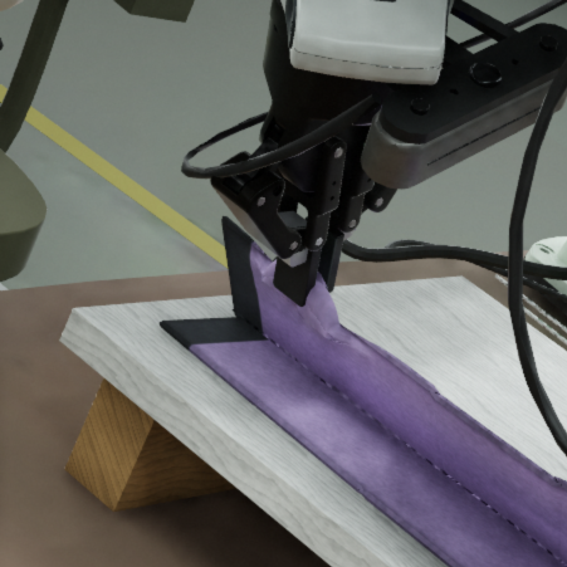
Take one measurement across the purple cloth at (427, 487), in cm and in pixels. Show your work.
Real size ≈ 6.4 cm
Endpoints: (398, 526), (478, 421)
Size in pixels = √((478 − 398)² + (526 − 421)²) = 132 px
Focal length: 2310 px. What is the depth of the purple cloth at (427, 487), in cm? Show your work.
Distance from the camera = focal length × real size ÷ size in pixels = 2310 × 6.4 ÷ 132 = 112.0 cm
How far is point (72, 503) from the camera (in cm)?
119.0
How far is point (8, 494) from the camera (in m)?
1.17
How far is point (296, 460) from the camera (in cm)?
113.2
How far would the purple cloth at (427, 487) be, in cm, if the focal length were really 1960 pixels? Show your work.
Distance from the camera = focal length × real size ÷ size in pixels = 1960 × 6.4 ÷ 132 = 95.0 cm
